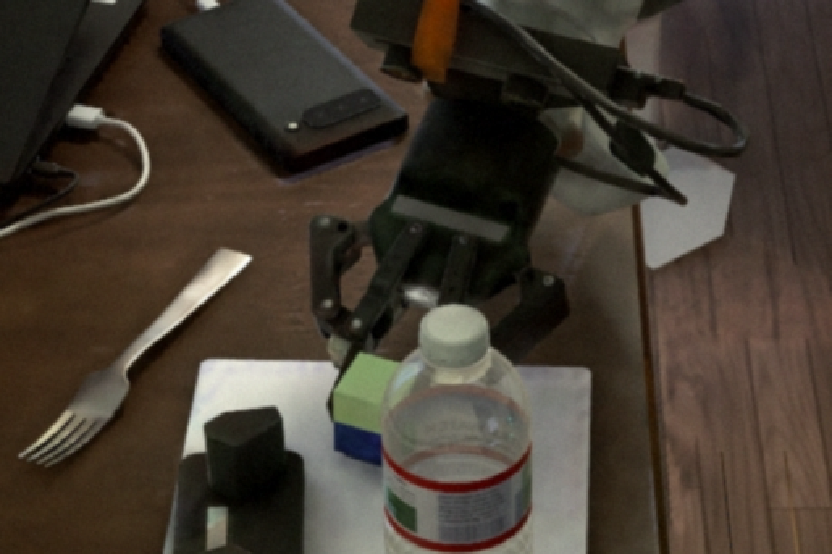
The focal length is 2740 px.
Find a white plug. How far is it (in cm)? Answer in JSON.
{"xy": [79, 117], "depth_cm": 157.8}
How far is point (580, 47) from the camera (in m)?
1.287
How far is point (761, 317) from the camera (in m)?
2.623
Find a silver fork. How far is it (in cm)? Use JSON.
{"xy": [99, 390], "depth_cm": 139.3}
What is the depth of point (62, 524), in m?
1.328
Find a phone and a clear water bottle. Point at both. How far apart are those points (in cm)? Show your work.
Phone: pixel (306, 79), depth ≈ 159.4 cm
Clear water bottle: pixel (443, 491), depth ≈ 112.9 cm
Gap in the image plane ≈ 21.9 cm
Depth gap = 159.4 - 112.9 = 46.5 cm
Total distance = √(gap in the image plane² + depth gap²) = √(21.9² + 46.5²) = 51.4 cm
